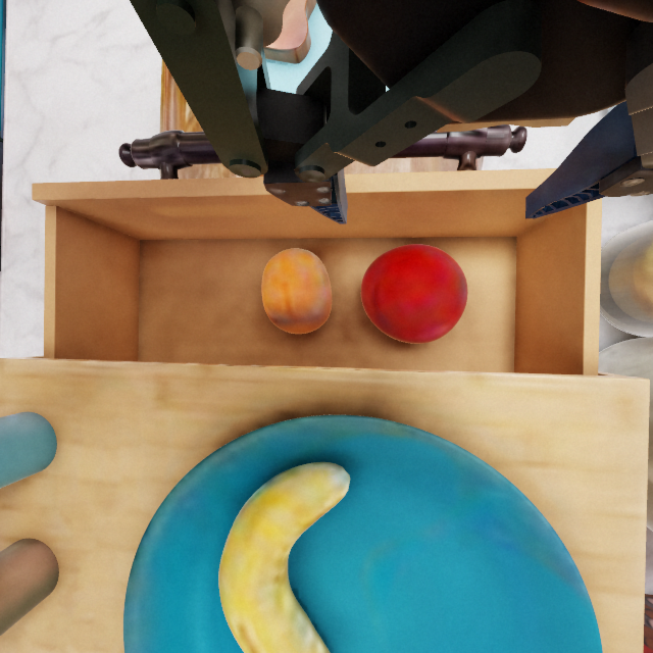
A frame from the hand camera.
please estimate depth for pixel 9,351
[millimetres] 366
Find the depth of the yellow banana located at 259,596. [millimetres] 166
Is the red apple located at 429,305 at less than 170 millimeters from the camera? No
